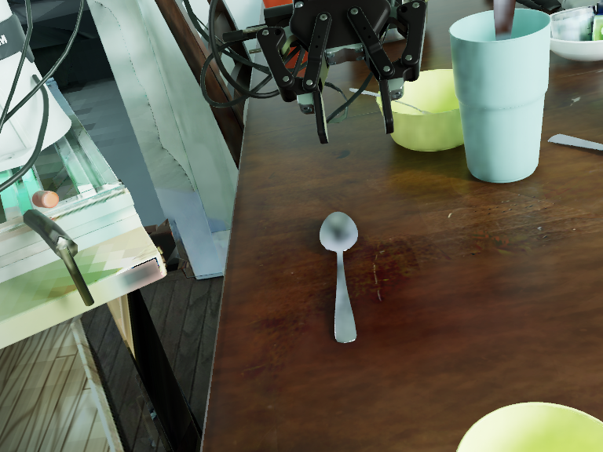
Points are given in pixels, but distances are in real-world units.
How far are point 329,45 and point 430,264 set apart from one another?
0.195 m

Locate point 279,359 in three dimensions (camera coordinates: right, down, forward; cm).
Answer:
(-1.6, 9.8, 46.9)

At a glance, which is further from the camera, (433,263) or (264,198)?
(264,198)

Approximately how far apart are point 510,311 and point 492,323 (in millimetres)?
19

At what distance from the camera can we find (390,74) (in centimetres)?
49.7

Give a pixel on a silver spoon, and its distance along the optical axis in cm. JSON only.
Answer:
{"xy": [334, 235], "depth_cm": 58.3}

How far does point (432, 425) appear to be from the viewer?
1.300 feet

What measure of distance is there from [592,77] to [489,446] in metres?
0.601

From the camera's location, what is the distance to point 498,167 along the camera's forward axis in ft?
1.956

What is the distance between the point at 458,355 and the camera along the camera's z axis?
1.442 ft

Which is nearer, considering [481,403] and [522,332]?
[481,403]

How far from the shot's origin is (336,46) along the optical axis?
20.26 inches

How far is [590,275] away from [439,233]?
129 mm

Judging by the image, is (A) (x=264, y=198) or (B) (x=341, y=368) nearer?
(B) (x=341, y=368)

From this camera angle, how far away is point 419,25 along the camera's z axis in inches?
19.87

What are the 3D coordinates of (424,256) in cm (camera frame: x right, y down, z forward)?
(10.3, 2.6, 53.8)

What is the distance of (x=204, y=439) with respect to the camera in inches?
16.56

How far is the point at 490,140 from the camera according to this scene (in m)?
0.582
